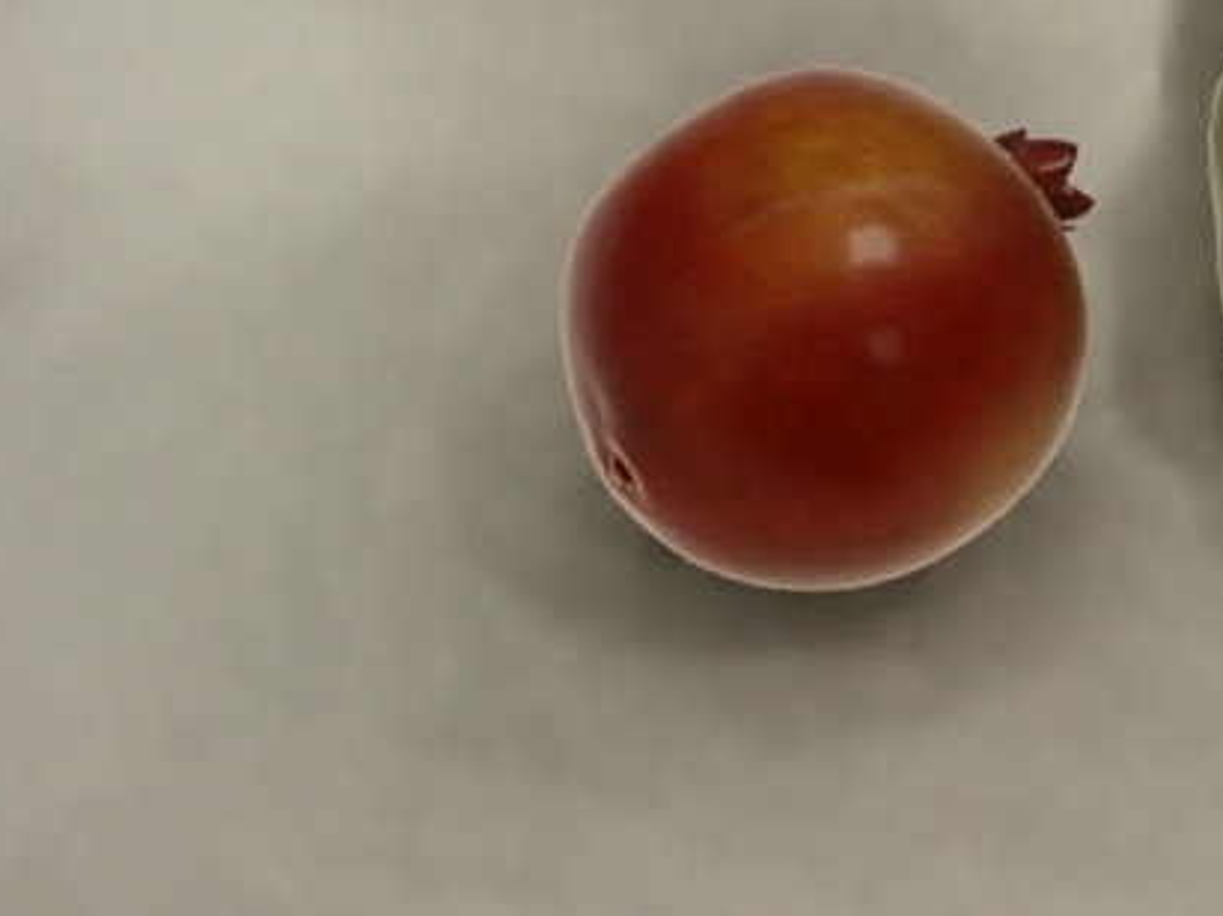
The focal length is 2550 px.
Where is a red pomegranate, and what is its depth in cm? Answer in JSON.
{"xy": [790, 432], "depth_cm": 34.6}
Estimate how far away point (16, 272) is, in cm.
43.6
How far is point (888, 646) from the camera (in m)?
0.386
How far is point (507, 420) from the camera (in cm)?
41.5
